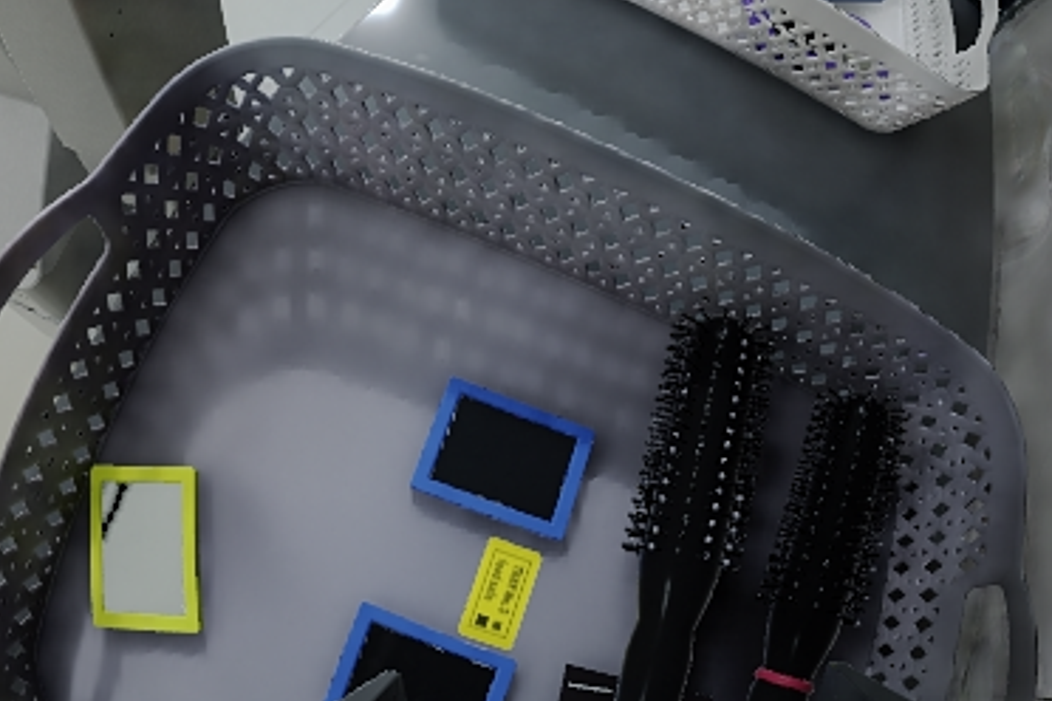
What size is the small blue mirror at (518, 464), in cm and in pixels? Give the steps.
True size ≈ 5.4 cm
Edge pixels: (430, 431), (579, 487)
Size in pixels = sqrt((579 - 430)^2 + (487 - 431)^2) = 159 px
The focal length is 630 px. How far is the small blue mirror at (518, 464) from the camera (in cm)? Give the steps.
Distance = focal length * true size / size in pixels = 630 * 5.4 / 159 = 21.4 cm
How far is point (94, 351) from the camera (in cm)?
15.8
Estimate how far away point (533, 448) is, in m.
0.215
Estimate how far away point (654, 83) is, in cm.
29.4
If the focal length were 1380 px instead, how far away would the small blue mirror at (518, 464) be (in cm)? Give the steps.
Distance = focal length * true size / size in pixels = 1380 * 5.4 / 159 = 46.9 cm
